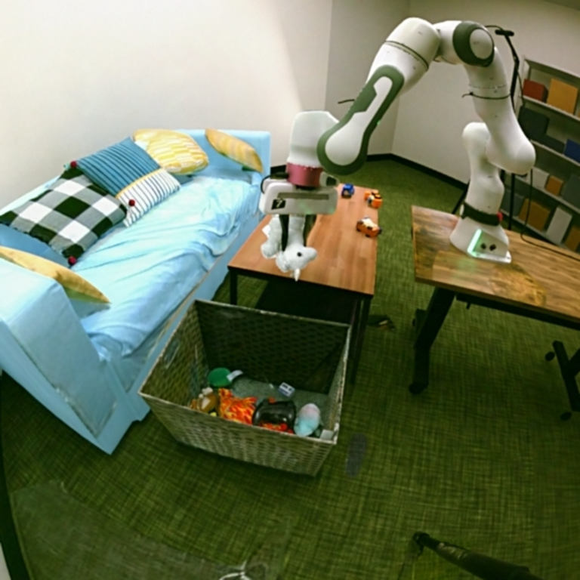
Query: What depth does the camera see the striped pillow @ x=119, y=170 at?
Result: About 114.3 cm
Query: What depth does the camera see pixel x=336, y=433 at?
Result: About 61.6 cm
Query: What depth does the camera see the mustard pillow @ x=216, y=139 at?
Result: About 154.6 cm
